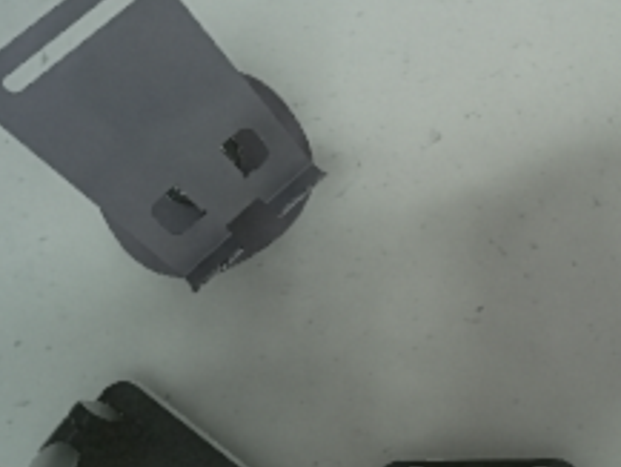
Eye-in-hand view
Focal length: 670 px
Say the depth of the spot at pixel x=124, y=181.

About 223 mm

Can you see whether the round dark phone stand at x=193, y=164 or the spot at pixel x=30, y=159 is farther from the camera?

The spot at pixel x=30, y=159

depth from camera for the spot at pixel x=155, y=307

About 274 mm

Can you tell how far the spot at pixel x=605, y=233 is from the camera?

About 236 mm

